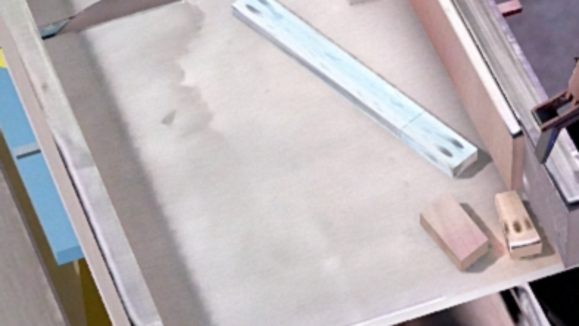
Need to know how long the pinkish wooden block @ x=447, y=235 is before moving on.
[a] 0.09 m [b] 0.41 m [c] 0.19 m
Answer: [a] 0.09 m
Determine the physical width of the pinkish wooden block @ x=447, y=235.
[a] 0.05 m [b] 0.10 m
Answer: [a] 0.05 m
